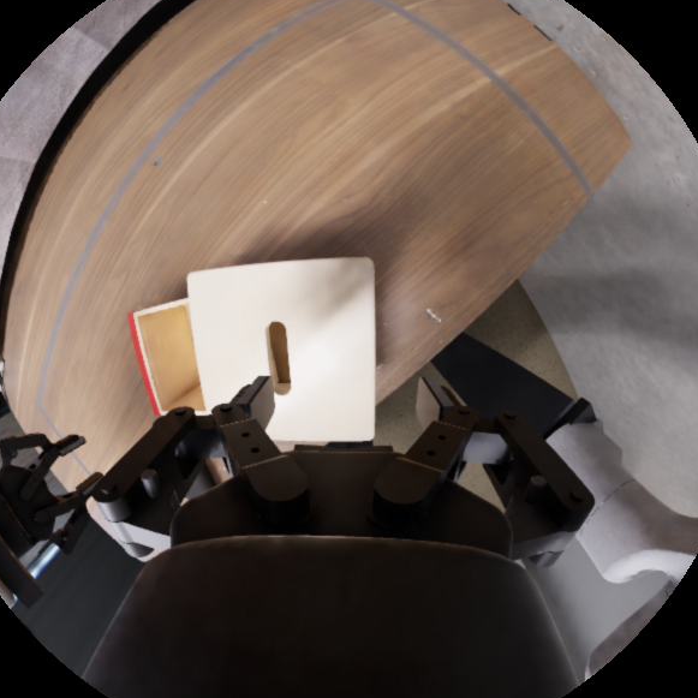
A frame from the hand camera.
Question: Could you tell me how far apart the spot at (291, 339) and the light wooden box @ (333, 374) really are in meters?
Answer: 0.042 m

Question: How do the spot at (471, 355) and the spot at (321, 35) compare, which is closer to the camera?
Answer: the spot at (321, 35)

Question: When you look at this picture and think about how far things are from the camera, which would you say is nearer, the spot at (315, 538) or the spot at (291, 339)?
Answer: the spot at (315, 538)

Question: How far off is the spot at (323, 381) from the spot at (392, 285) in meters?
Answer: 0.147 m

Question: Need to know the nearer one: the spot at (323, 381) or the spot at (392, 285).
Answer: the spot at (323, 381)

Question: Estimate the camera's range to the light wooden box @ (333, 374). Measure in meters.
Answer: 0.220 m

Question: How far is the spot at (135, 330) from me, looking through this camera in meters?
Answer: 0.233 m

